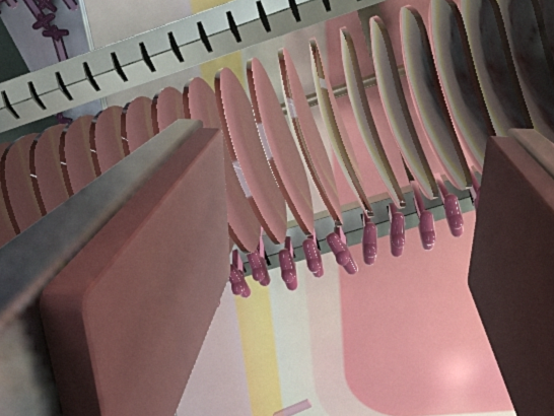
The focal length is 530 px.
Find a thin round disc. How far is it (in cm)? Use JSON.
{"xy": [429, 115], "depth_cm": 16.2}
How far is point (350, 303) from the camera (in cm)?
29.1
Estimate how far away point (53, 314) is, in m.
0.035
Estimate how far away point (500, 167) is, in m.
0.065
